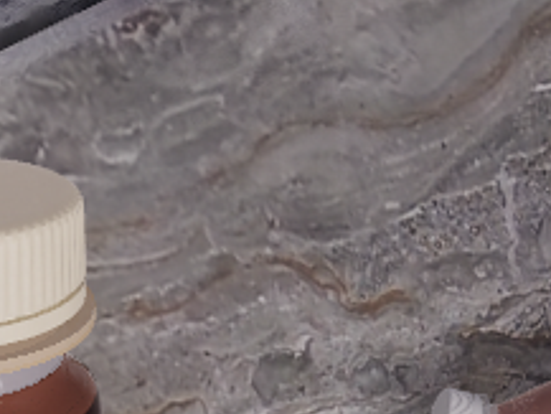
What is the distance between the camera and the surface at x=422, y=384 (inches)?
27.1
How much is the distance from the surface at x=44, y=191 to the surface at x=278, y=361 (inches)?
18.5
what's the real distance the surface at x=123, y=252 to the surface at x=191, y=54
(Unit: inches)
4.2
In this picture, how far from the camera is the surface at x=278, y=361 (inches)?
26.7
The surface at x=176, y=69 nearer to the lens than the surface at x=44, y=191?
No
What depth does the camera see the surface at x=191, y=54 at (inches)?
28.4
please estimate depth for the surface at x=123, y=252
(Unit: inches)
26.8
